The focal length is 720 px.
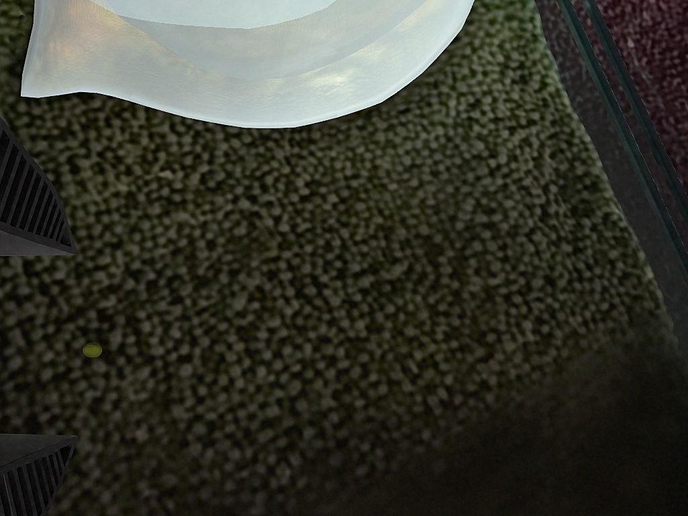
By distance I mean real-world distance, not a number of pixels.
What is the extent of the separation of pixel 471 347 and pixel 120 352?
0.122 meters

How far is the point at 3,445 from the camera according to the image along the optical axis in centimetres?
15.9

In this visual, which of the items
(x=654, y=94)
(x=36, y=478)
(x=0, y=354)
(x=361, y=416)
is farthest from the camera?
(x=654, y=94)

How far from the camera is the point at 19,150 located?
0.495ft

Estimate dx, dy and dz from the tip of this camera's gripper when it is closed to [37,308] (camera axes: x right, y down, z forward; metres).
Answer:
(-0.022, -0.005, 0.055)

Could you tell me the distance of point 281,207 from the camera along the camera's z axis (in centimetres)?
26.7

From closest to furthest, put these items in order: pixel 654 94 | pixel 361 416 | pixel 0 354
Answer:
pixel 0 354 → pixel 361 416 → pixel 654 94

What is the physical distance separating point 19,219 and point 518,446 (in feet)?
0.601

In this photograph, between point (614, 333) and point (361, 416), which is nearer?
point (361, 416)

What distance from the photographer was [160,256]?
0.253 m

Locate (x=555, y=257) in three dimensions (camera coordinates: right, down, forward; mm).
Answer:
(82, 0, 280)

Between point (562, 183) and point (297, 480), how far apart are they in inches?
6.34

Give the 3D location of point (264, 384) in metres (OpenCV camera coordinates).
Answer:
(-0.026, 0.042, 0.240)

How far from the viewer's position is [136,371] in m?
0.233

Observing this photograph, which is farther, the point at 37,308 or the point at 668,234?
the point at 668,234

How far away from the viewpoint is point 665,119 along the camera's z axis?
0.539 meters

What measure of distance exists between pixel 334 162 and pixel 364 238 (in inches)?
1.33

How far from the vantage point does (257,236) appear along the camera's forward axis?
26.1 centimetres

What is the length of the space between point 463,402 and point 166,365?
10.3 cm

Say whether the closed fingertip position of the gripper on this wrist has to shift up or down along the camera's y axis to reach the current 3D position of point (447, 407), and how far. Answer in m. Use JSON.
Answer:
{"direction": "down", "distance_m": 0.031}

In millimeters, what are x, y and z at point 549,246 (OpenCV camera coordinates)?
(80, -4, 280)

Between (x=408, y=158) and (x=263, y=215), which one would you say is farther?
(x=408, y=158)

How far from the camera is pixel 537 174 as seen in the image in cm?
29.3

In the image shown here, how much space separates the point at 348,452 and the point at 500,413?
0.188ft

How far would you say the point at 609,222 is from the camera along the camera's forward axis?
0.297m

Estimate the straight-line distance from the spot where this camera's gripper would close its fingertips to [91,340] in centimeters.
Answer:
5.7

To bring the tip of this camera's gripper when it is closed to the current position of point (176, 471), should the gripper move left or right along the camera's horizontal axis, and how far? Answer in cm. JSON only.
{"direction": "right", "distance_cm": 2.4}
